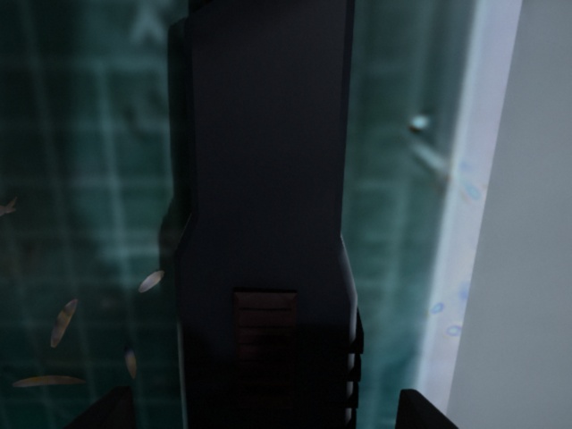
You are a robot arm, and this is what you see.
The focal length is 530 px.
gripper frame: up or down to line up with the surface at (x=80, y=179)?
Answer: up
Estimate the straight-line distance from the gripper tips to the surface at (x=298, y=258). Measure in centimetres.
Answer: 3.2 centimetres
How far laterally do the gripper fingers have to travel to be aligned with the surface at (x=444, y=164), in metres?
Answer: 0.038 metres to the right
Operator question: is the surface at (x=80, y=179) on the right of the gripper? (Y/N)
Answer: N
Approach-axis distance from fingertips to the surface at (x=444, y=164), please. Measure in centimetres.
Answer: 2.8 centimetres
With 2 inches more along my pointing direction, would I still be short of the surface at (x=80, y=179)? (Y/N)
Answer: N
